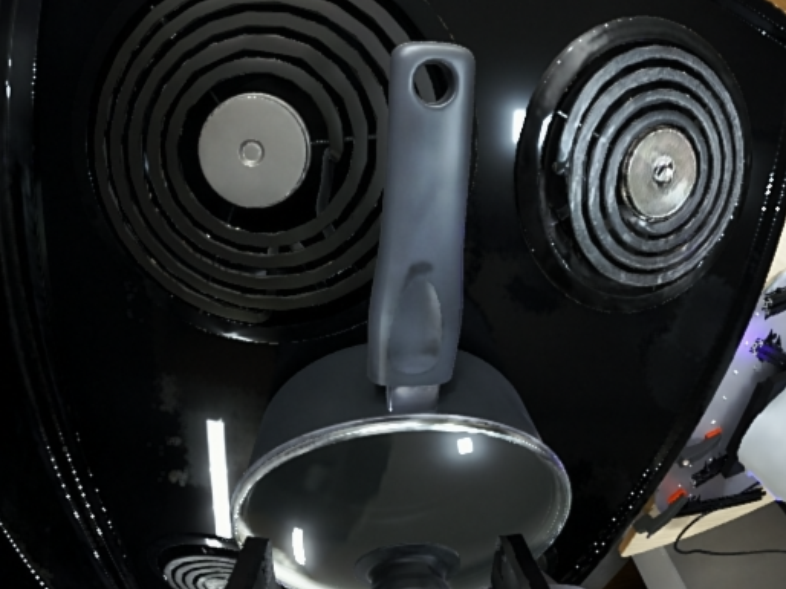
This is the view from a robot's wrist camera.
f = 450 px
Prompt: Say whether the arm needs to shift left or right to align with the glass lid @ (404, 539).
Response: Going by the photo, right.

Prompt: Is the tool tip left of the spot at pixel (9, 81)? (Y/N)
Response: N

Prompt: What would it take, sideways and vertically, for the arm to point at the pot @ (416, 259)? [millimetres]
Response: Go 12 millimetres to the right and 94 millimetres up.

Prompt: Are the gripper fingertips closer than 240 millimetres to the spot at pixel (465, 383)? (Y/N)
Response: Y

Prompt: Approach-axis distance from fingertips to the pot @ (416, 259), please. [millimetres]
Response: 34 millimetres along the approach axis.

Prompt: Based on the wrist camera, what up or down move of the end effector aligns it with the spot at pixel (710, 299)? [millimetres]
Response: Should be 59 millimetres up.

